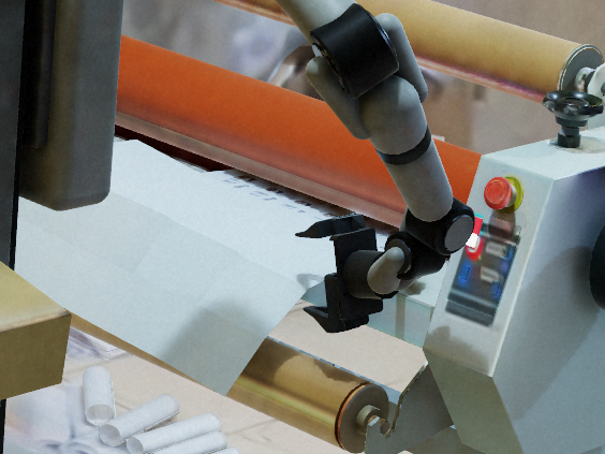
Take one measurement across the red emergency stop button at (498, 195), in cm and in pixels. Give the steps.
Physical span ≈ 3.8 cm
Edge pixels: (498, 177), (498, 209)
Apparent span = 209 − 177 = 32 px
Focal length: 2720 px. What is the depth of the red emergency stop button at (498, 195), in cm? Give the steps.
Distance = focal length × physical span ÷ apparent span = 2720 × 3.8 ÷ 32 = 323.0 cm
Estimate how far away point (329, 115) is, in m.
3.559
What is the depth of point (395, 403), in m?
3.671
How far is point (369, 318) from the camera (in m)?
3.332
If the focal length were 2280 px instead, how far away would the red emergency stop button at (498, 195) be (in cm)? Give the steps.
Distance = focal length × physical span ÷ apparent span = 2280 × 3.8 ÷ 32 = 270.8 cm
